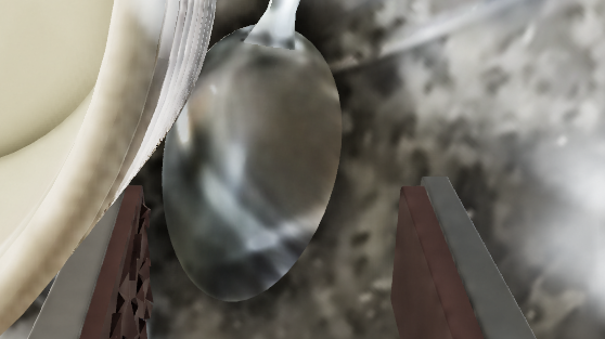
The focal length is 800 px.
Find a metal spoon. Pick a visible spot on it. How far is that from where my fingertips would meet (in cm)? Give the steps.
Where the fingertips would meet: pixel (274, 243), depth ≈ 11.2 cm
Metal spoon: pixel (272, 167), depth ≈ 13.0 cm
Forward = object depth − fingertip depth = 13.0 − 11.2 = 1.8 cm
Right of the fingertips ≈ 0.0 cm
Down from the fingertips ≈ -1.1 cm
Straight-line distance = √(forward² + right² + down²) = √(1.8² + 0.0² + (-1.1)²) = 2.1 cm
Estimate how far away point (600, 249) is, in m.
0.134
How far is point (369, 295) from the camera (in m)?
0.136
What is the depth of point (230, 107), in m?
0.126
